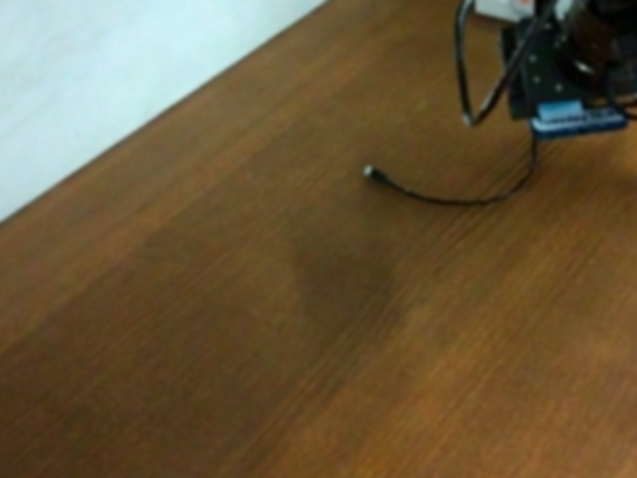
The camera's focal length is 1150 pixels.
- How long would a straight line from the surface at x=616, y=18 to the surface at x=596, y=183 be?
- 44.2 centimetres
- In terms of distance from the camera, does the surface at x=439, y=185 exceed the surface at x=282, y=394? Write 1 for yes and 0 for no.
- 1
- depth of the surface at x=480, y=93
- 126.4 centimetres
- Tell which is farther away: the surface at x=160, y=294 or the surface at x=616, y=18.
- the surface at x=160, y=294
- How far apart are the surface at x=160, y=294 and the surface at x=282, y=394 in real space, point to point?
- 17.6 centimetres
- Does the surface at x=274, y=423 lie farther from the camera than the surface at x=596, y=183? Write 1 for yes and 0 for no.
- 0
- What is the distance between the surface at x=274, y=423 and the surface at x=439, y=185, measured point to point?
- 33.9 centimetres
